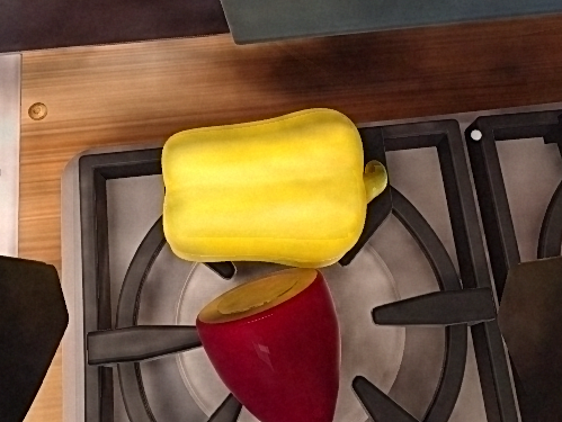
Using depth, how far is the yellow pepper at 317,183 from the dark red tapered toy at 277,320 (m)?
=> 0.037
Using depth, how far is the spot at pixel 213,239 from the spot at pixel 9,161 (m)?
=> 0.117
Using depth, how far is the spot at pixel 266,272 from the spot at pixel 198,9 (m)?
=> 0.103
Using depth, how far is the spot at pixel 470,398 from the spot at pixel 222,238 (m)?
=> 0.104
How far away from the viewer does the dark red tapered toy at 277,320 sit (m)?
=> 0.156
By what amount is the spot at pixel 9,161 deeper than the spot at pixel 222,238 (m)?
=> 0.074
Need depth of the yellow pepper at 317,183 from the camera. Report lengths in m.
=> 0.155
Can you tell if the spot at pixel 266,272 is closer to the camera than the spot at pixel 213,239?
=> Nope
